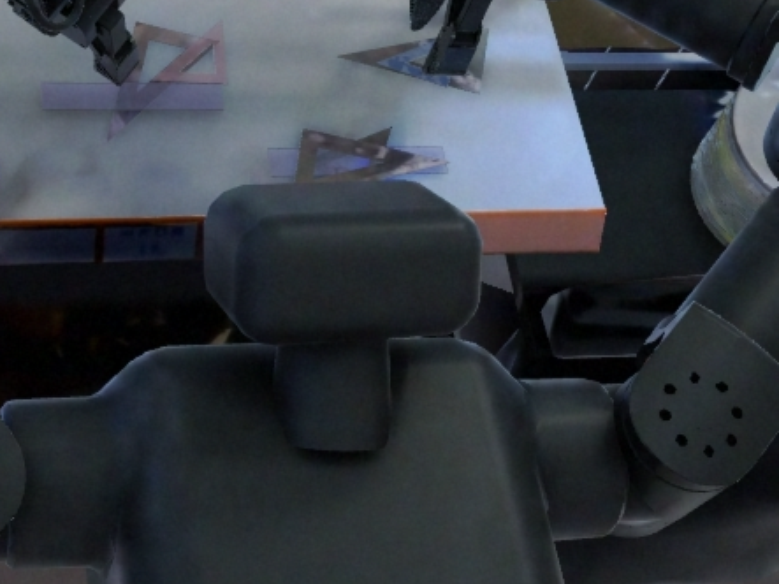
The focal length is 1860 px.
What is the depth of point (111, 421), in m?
1.085
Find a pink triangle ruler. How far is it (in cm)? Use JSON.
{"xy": [220, 65], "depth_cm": 166.2}
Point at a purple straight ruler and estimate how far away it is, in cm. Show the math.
Location: (155, 102)
Edges: (42, 96), (222, 96)
Size in pixels = 222 − 42 = 180 px
Real size ≈ 15.9 cm
Depth = focal length × real size / size in pixels = 1860 × 15.9 / 180 = 164.3 cm
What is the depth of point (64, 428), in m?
1.078
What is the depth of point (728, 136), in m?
1.876
